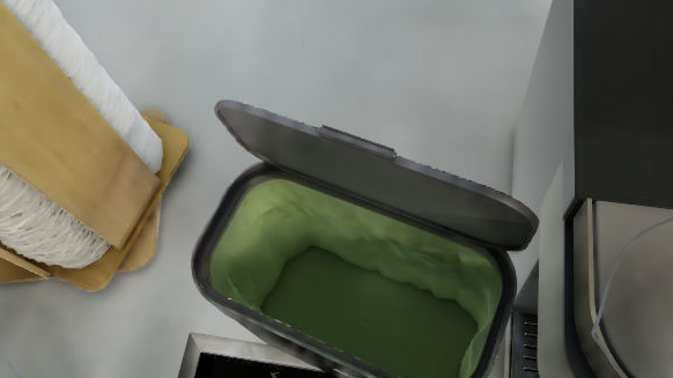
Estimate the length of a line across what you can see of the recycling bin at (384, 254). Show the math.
Physical size ≈ 25.0 cm
Edges: (216, 206), (507, 322)
Apparent size = √((507 − 216)² + (322 − 206)²) = 313 px
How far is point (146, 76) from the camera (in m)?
0.86
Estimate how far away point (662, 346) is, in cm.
31.3
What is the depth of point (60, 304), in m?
0.71
